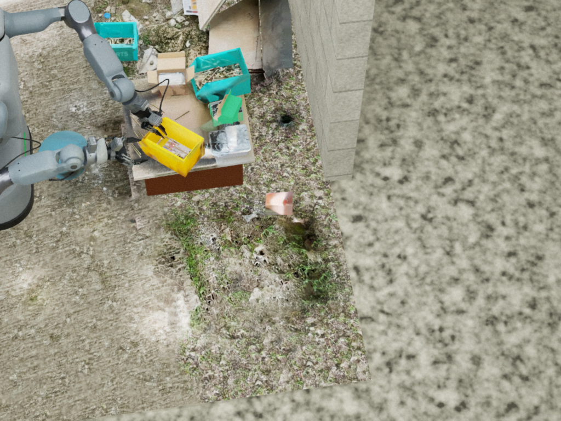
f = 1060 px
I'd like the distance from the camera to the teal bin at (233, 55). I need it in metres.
That's 4.63 m.
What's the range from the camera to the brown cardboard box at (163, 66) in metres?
4.62 m, roughly.
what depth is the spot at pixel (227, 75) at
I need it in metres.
Roughly 4.64 m.
